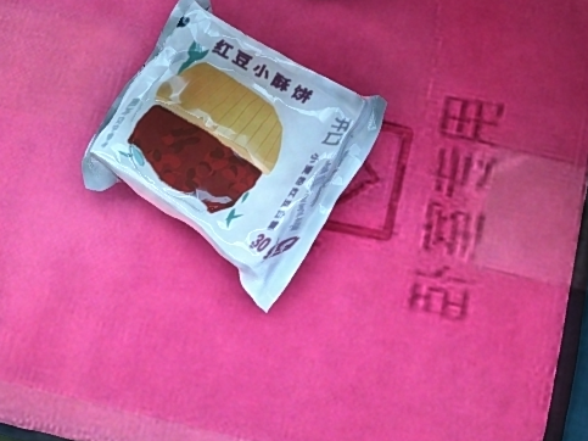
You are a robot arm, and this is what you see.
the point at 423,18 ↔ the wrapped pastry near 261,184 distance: 0.115 m
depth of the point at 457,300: 0.268 m
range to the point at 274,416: 0.255 m
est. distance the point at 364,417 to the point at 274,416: 0.036 m
